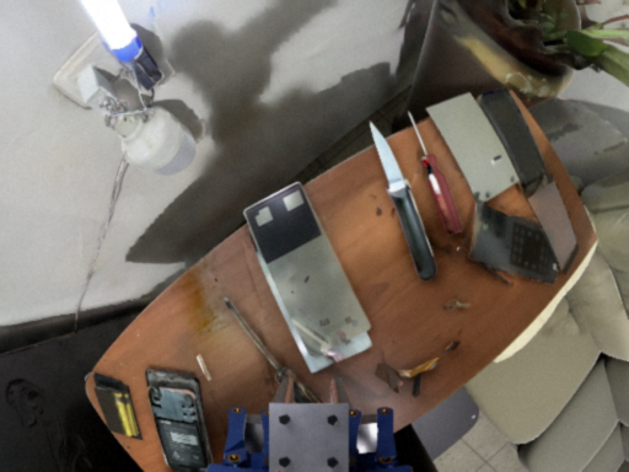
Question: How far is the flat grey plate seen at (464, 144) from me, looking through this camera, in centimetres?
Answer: 27.0 cm

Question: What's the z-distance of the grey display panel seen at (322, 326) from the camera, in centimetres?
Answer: 25.9 cm

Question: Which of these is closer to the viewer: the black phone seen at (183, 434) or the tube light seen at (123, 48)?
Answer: The tube light

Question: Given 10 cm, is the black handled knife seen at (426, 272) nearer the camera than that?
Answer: Nope

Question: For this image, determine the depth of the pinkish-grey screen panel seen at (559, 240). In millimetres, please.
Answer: 262 mm

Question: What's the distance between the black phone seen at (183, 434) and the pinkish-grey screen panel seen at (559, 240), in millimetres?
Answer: 507 mm

